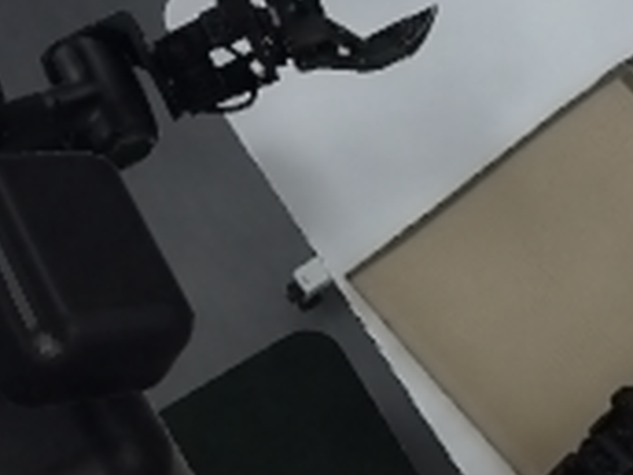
Prompt: How far is the brown folded panel at (612, 226) from me, looking through this camera, in feet?
Response: Approx. 5.0 ft

Prompt: If I'm looking through this camera, how far away is point (222, 255), in feet?
Response: Approx. 8.1 ft

Prompt: How far do you reckon point (307, 406) is from point (97, 119), in feet?
Response: Approx. 2.3 ft

Prompt: Camera-to-point (97, 119) range, in feet?
Response: Approx. 4.7 ft

Prompt: How far does point (31, 392) sit from point (598, 428), in feet?
Response: Approx. 2.1 ft

Prompt: Need to know the nearer one: point (598, 428) or point (31, 392).
Response: Point (31, 392)

Prompt: Distance of point (138, 307) from camera < 2 ft? Write 1 for yes and 0 for no.
Response: 0

